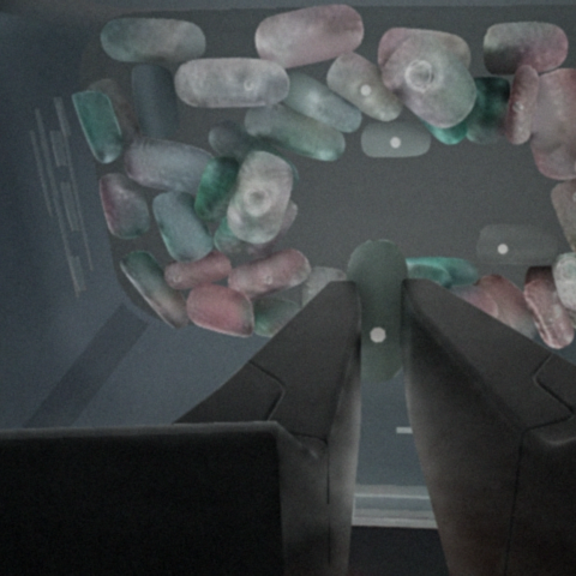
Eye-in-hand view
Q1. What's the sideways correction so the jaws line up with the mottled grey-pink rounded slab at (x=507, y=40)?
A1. 3.3 centimetres right.

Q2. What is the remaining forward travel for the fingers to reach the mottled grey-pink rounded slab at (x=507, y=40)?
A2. 6.3 centimetres.

